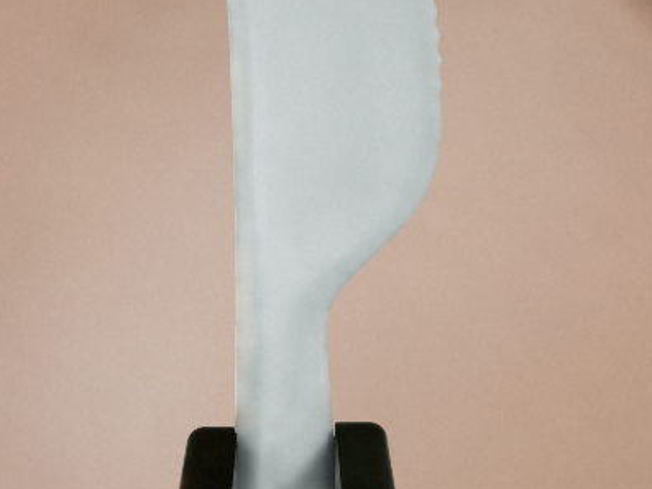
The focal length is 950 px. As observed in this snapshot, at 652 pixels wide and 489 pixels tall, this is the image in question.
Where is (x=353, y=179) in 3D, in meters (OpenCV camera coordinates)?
(0.003, -0.007, 0.105)

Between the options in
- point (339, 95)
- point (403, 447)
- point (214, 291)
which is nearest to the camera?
point (339, 95)

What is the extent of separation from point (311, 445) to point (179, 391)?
0.261 m

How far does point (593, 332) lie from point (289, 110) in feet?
0.944

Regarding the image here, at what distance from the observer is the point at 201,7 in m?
0.313

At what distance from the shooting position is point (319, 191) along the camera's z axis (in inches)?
4.14

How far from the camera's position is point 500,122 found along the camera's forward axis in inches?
13.07

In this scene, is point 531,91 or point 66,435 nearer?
point 531,91

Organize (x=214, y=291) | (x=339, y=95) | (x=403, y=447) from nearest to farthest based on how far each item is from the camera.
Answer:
(x=339, y=95)
(x=214, y=291)
(x=403, y=447)

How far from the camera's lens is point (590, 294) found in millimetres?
358

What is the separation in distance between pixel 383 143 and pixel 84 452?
1.010 ft

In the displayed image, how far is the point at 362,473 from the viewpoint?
10.9 cm

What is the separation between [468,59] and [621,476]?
18.5 centimetres

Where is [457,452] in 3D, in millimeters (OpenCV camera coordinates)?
(53, 83, 383)

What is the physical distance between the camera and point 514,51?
32.3 cm

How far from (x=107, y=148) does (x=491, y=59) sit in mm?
137

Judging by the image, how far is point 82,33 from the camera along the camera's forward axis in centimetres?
31.5

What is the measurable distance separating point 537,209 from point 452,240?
32 mm

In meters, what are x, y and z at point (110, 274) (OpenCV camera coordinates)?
(-0.080, 0.011, 0.349)

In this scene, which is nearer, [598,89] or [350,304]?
[598,89]

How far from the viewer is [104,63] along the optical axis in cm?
31.9

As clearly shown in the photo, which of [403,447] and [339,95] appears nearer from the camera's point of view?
[339,95]

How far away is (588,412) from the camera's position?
1.241 ft
